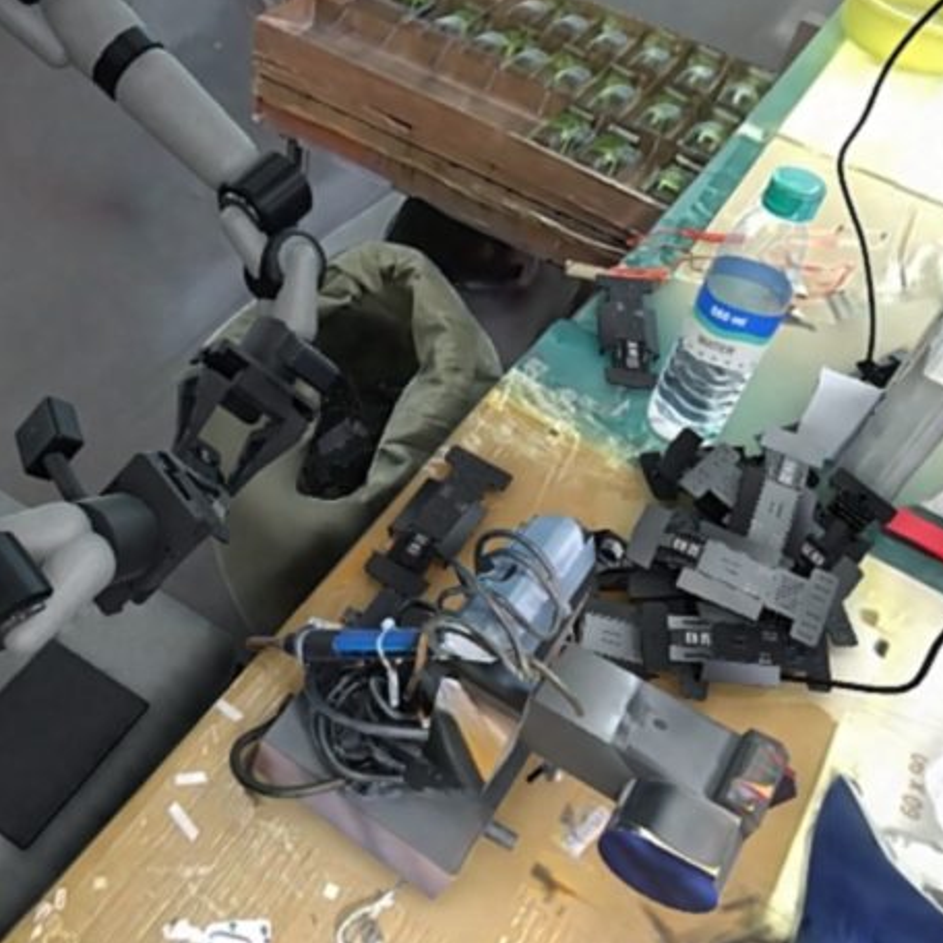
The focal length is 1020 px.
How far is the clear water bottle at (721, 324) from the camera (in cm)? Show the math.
Actual size ≈ 5.8 cm
Edge pixels: (688, 310), (767, 345)
Size in pixels = sqrt((767 - 688)^2 + (345 - 310)^2) = 86 px
Distance from the camera = focal length * actual size / size in pixels = 1020 * 5.8 / 86 = 68.8 cm
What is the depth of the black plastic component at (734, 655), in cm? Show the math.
Actual size ≈ 4.2 cm
Edge pixels: (732, 684), (738, 616)
Size in pixels = sqrt((738 - 732)^2 + (684 - 616)^2) = 68 px
Distance from the camera = focal length * actual size / size in pixels = 1020 * 4.2 / 68 = 63.0 cm
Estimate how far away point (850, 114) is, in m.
1.121
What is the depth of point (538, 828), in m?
0.573
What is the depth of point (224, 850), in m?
0.546
